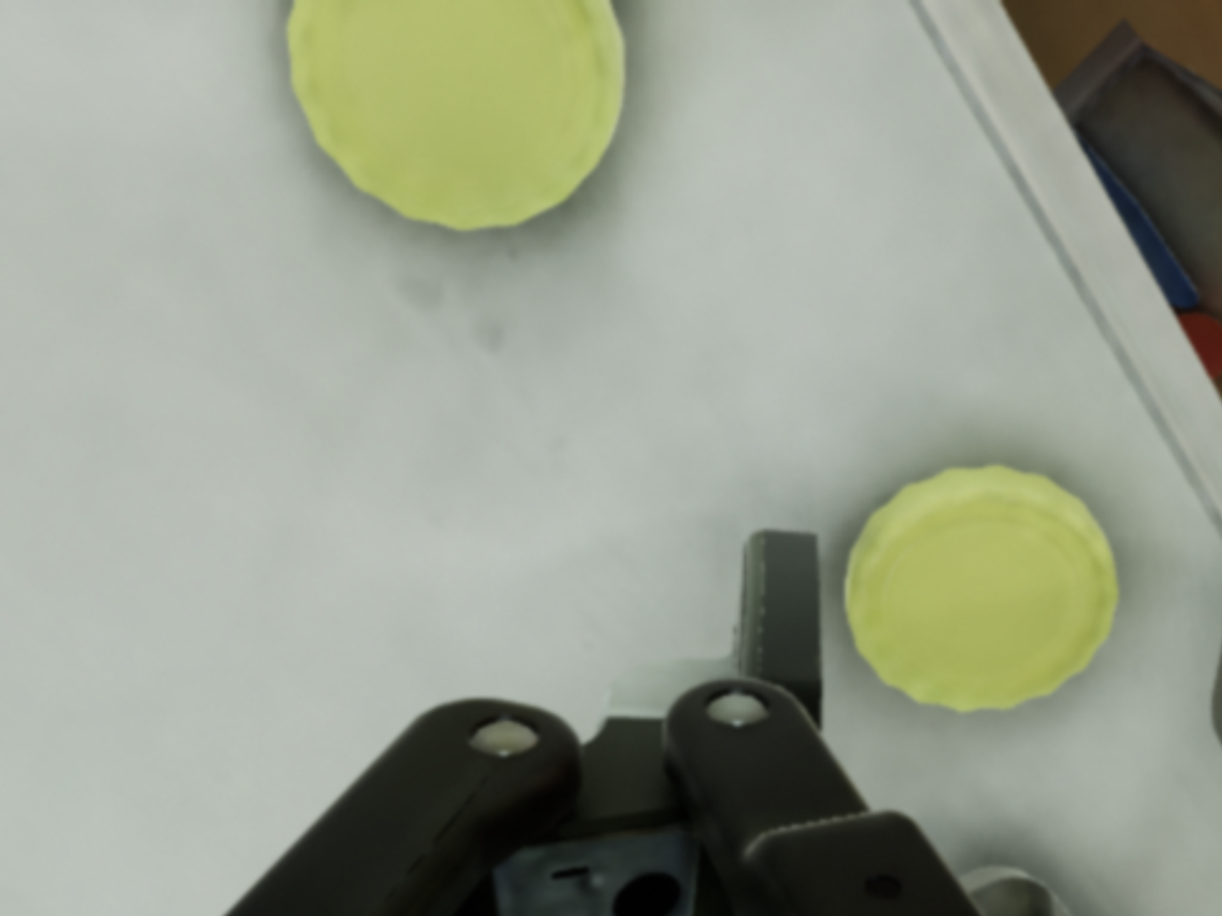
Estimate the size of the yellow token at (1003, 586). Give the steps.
Actual size ≈ 3.2 cm
Edge pixels: (845, 597), (1115, 579)
Size in the image = √((1115 - 845)² + (597 - 579)²) = 271 px
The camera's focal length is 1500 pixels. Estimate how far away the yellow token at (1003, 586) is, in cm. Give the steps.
Depth = focal length · actual size / size in the image = 1500 · 3.2 / 271 = 17.7 cm
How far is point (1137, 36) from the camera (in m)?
0.532
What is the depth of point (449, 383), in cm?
17.1
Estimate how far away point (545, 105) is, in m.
0.149
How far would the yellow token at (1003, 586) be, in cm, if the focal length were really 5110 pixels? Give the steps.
Depth = focal length · actual size / size in the image = 5110 · 3.2 / 271 = 60.3 cm
